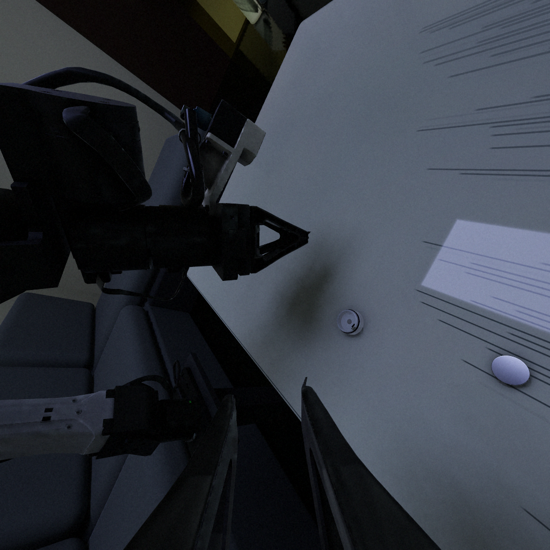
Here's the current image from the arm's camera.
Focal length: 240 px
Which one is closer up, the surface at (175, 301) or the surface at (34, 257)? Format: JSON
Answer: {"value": "surface at (34, 257)"}
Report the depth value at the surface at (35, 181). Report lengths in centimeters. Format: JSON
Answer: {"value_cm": 15}
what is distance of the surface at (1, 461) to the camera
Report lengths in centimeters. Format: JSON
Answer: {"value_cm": 27}
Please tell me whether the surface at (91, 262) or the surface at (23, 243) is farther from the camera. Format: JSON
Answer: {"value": "surface at (91, 262)"}
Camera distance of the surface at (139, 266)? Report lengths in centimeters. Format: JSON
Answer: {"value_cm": 20}
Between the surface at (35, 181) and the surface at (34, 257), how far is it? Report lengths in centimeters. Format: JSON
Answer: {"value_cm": 5}
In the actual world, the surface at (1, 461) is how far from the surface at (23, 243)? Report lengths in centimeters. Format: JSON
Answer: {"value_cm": 31}
